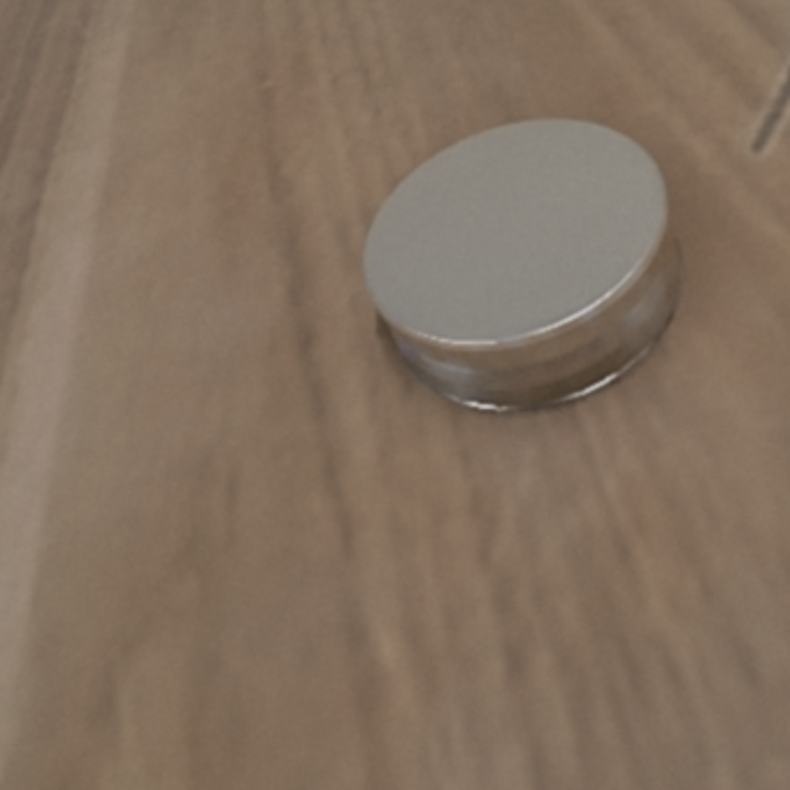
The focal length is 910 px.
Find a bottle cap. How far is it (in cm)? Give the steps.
Location: (503, 256)
Edges: (392, 333), (666, 197)
Apparent span = √((666 − 392)² + (333 − 197)²) = 306 px
Actual span ≈ 3.5 cm
Distance = focal length × actual span / apparent span = 910 × 3.5 / 306 = 10.4 cm
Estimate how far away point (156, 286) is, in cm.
14.3
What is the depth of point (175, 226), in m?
0.15
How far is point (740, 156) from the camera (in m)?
0.12
